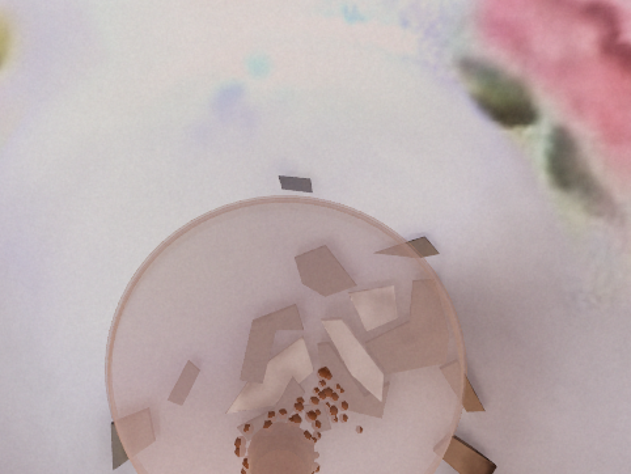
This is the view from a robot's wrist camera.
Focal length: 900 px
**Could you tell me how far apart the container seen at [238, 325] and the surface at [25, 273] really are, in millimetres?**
I get 55 millimetres.

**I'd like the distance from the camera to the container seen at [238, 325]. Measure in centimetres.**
Looks like 15.9 centimetres.

